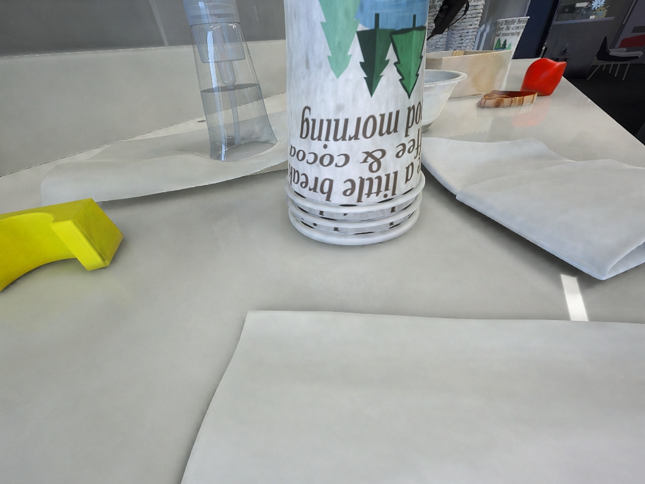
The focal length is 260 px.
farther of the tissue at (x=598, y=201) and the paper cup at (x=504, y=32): The paper cup.
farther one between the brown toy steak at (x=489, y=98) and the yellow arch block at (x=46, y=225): The brown toy steak.
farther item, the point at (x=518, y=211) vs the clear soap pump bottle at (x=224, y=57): The clear soap pump bottle at (x=224, y=57).
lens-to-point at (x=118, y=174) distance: 21.3 cm.
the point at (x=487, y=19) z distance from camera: 92.8 cm.
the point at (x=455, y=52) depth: 53.0 cm.
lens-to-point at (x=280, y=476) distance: 6.7 cm.
